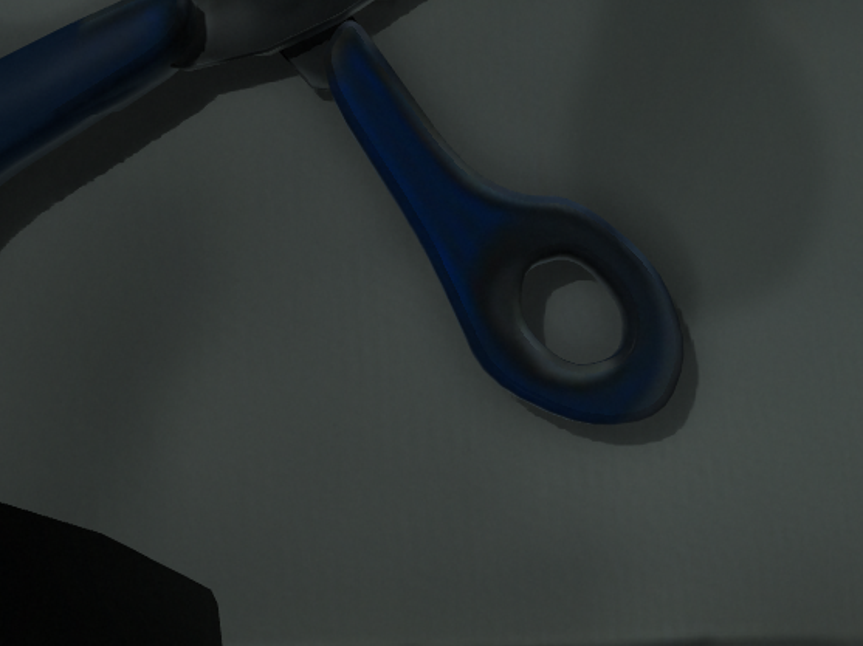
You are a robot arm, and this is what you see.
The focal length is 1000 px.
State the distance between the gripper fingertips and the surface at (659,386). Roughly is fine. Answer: ~10 cm
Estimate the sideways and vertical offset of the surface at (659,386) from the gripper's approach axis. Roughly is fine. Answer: 2 cm to the right and 3 cm down
